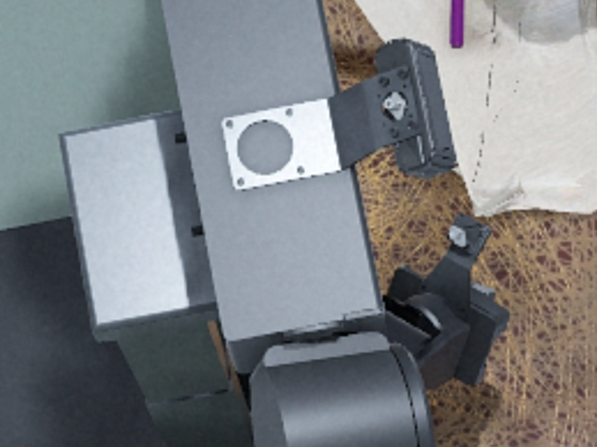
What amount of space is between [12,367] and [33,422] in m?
0.066

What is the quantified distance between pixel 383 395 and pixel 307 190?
0.500 ft

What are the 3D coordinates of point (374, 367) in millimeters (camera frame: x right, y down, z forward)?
(52, 99, 2012)

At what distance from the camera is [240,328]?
2003 millimetres

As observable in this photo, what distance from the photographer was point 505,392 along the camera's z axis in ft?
8.692

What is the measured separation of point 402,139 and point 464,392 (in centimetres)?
70.1

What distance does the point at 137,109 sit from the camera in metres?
3.507

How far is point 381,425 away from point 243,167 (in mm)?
204

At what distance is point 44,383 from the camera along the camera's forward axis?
318.5cm

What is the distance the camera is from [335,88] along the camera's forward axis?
204.3cm

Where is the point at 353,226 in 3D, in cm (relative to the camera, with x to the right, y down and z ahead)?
(3.8, 0.2, 201.7)

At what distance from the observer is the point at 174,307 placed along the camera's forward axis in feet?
6.983

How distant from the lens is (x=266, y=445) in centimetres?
204.8

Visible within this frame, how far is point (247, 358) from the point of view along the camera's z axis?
2.065 m

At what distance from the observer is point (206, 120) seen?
2041 millimetres

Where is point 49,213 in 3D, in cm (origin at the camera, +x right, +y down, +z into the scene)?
(-29.7, -1.2, 348.0)
